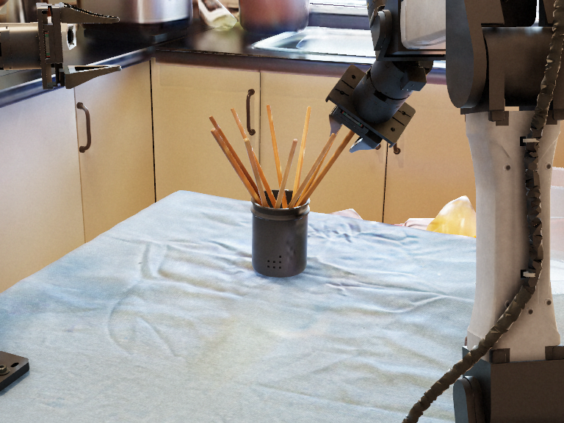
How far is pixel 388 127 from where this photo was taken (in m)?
1.038

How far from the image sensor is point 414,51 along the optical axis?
0.877m

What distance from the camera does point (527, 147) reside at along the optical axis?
2.119 ft

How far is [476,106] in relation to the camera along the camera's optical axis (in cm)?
66.7

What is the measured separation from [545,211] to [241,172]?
53.5 cm

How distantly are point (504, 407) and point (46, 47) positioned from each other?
2.283ft

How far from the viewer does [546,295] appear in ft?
2.185

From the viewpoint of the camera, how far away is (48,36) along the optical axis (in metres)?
1.042

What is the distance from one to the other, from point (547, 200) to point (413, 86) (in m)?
0.318

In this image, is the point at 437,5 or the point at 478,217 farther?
the point at 437,5

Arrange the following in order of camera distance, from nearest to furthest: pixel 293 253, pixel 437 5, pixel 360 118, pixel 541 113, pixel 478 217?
pixel 541 113, pixel 478 217, pixel 437 5, pixel 360 118, pixel 293 253

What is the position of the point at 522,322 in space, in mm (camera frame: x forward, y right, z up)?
(663, 186, -86)

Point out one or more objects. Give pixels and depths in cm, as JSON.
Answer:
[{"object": "wooden chopstick", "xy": [335, 154], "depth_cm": 112.5}, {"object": "dark grey chopstick holder", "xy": [288, 228], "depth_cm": 114.3}]

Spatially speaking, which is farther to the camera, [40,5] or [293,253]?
[293,253]

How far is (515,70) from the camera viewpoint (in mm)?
644

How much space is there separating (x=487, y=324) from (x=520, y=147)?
14.1cm

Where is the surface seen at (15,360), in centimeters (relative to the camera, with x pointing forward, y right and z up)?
(93.1, -29.0, -16.3)

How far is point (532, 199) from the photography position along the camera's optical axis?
646mm
